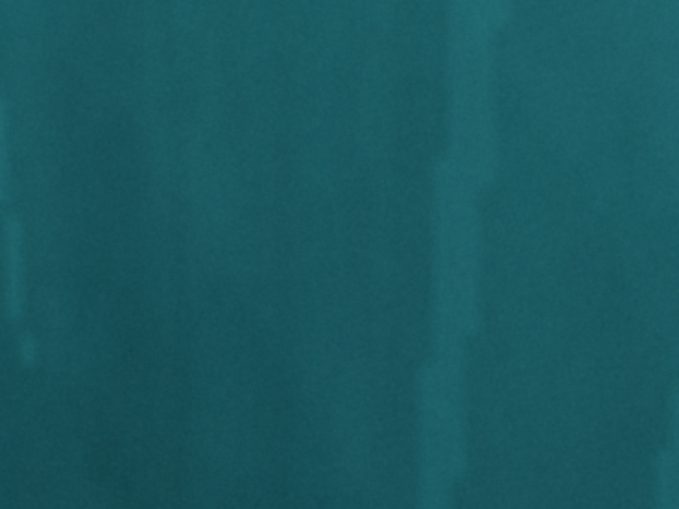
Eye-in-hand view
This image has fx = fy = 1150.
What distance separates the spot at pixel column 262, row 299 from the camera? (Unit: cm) Looks like 8.8 centimeters.
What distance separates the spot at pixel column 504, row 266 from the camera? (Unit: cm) Looks like 9.0 centimeters.
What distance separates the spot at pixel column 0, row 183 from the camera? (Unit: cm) Looks like 7.3 centimeters.
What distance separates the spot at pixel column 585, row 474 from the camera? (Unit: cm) Looks like 9.3 centimeters.
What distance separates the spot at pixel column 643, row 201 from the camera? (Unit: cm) Looks like 8.6 centimeters.
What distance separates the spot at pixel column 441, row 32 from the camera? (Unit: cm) Looks like 8.5 centimeters.
